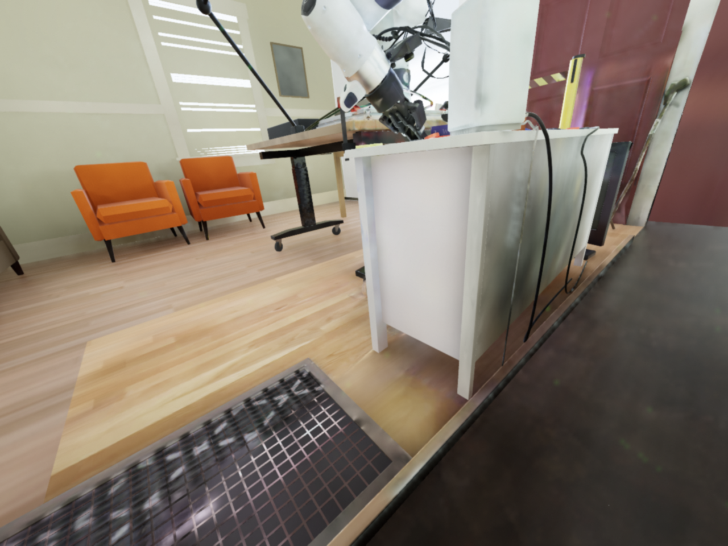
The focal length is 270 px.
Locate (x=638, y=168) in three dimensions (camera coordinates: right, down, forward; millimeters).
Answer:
(1745, -667, 1722)

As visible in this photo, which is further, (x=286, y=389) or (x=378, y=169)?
(x=286, y=389)

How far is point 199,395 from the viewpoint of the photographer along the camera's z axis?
796 mm

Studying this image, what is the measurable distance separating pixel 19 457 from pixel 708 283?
2.34 meters

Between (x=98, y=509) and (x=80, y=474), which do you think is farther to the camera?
(x=80, y=474)

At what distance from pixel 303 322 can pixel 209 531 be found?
2.229ft

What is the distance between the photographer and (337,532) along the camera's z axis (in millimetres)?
471

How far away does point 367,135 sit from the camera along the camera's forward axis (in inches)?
40.28

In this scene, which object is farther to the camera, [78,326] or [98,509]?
[78,326]

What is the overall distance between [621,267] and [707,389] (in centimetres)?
82.6

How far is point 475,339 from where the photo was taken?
2.082ft

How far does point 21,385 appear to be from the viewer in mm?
906

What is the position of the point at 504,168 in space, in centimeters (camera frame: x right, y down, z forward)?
(27.6, -20.4, 53.0)

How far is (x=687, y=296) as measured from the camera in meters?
1.05

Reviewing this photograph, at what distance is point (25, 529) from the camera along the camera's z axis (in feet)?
1.71

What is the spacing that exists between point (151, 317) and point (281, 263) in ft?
2.49

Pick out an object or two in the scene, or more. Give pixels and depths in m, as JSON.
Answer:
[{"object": "black cable", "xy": [567, 273], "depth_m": 0.971}]

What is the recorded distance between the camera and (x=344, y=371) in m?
0.83
